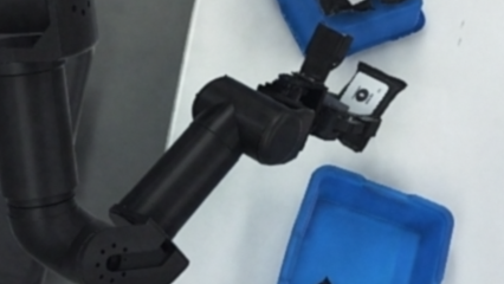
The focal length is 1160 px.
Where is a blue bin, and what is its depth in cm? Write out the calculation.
Location: (347, 211)
Endpoints: (291, 232), (444, 274)
Size in pixels = √((444 - 291)² + (274 - 232)²) = 159 px
True size ≈ 24.5 cm
Depth = focal length × true size / size in pixels = 1160 × 24.5 / 159 = 178.7 cm
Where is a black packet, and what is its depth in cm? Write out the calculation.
Location: (361, 92)
Endpoints: (351, 80), (389, 104)
Size in pixels = √((389 - 351)² + (104 - 80)²) = 45 px
True size ≈ 6.8 cm
Depth = focal length × true size / size in pixels = 1160 × 6.8 / 45 = 175.3 cm
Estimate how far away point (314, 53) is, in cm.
155.2
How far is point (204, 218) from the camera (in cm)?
180.1
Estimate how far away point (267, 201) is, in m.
1.838
